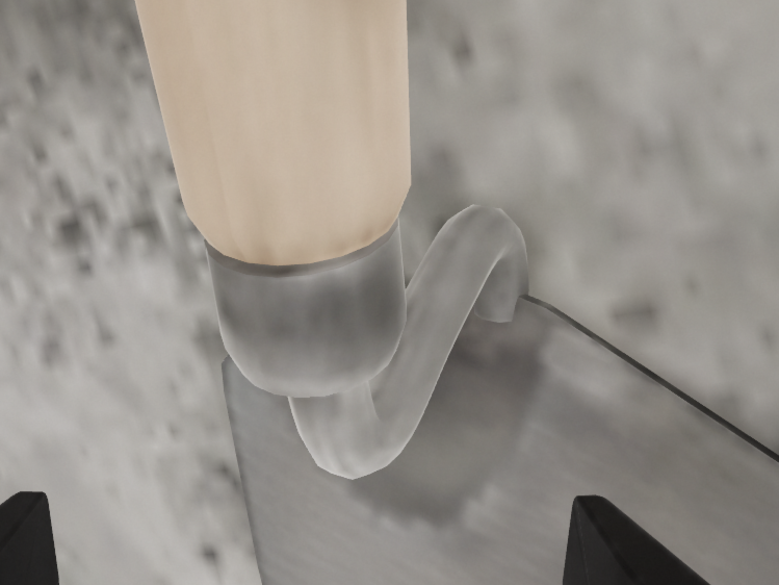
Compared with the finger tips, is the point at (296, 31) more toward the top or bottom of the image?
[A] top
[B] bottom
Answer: A
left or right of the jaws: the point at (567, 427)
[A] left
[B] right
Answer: B
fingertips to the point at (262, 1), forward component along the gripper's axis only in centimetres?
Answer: 0.9 cm.
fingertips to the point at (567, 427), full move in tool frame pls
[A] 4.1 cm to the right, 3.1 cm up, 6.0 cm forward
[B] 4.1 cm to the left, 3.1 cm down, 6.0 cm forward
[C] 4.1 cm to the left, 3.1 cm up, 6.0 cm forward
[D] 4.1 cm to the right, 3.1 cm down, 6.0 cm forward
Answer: D
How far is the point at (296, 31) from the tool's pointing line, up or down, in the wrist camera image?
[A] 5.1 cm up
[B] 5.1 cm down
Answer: A
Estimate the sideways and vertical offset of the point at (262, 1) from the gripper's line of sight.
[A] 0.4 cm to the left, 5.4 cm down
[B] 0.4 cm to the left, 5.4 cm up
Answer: B
